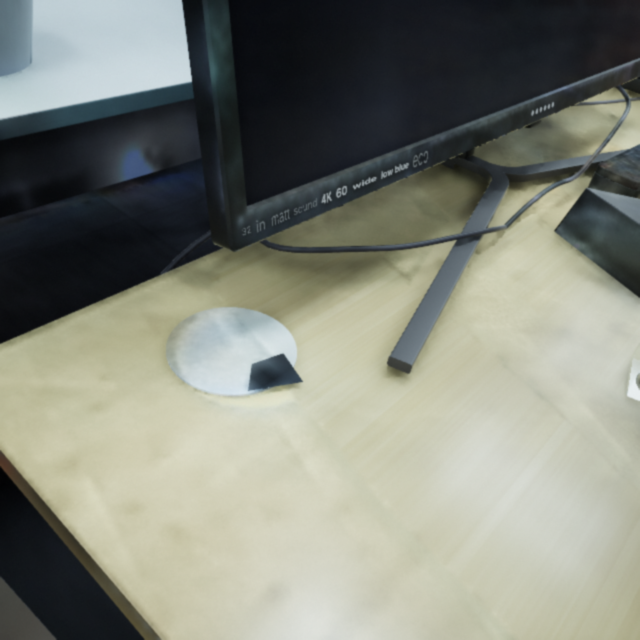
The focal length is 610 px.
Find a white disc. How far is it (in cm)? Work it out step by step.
Position in the image: (222, 360)
Endpoints: (168, 362), (294, 340)
Apparent size = √((294 - 168)² + (362 - 340)²) = 128 px
Actual size ≈ 7.7 cm
Depth = focal length · actual size / apparent size = 610 · 7.7 / 128 = 36.7 cm
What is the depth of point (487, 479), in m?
0.32
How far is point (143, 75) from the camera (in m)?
0.72
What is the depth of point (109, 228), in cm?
187.7
